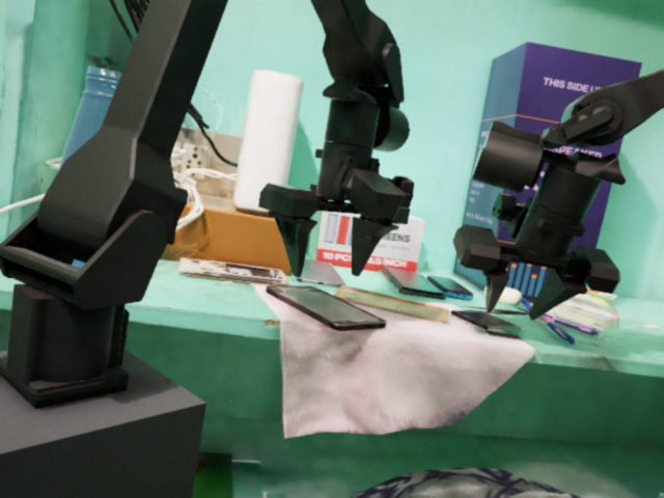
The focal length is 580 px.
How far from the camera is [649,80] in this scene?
58.1 cm

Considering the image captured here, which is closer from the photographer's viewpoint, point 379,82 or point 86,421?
point 86,421

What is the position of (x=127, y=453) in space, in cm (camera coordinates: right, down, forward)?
(-12.9, 12.9, 36.4)

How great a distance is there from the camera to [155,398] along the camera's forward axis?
397 mm

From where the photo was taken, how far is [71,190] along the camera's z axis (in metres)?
0.380

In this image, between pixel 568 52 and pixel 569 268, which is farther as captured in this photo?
pixel 568 52

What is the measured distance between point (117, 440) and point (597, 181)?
50.9 cm

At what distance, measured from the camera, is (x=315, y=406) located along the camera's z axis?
0.643m

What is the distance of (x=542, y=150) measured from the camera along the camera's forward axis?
1.985 ft

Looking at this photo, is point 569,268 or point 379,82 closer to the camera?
point 379,82

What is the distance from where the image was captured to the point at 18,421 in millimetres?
338

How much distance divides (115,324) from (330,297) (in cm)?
36.7

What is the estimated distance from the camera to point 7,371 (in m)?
0.374

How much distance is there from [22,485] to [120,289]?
121mm

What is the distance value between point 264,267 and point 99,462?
0.516m

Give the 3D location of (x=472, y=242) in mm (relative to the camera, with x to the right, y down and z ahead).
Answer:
(157, -8, 643)

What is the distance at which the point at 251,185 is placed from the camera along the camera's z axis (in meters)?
0.839
